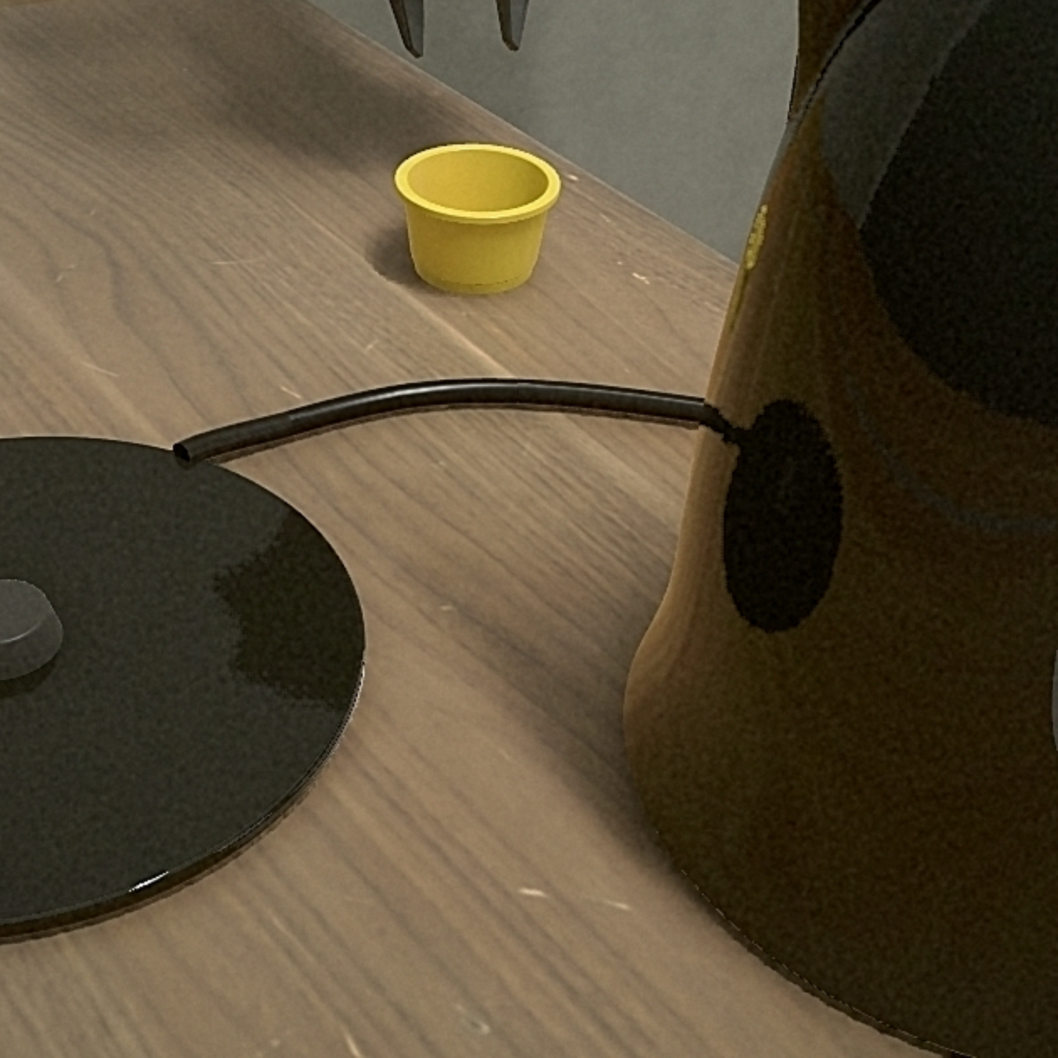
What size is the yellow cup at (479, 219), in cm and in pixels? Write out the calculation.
Real size ≈ 4.6 cm
Opposite edges: (406, 219), (545, 219)
Size in the image = 545 − 406 = 139 px
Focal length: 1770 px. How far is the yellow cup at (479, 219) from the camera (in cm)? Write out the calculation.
Depth = focal length × real size ÷ size in the image = 1770 × 4.6 ÷ 139 = 58.6 cm
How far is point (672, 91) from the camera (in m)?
1.46
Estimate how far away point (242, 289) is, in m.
0.58
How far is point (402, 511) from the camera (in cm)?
48.4
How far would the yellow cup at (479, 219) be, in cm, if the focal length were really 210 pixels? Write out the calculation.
Depth = focal length × real size ÷ size in the image = 210 × 4.6 ÷ 139 = 6.9 cm
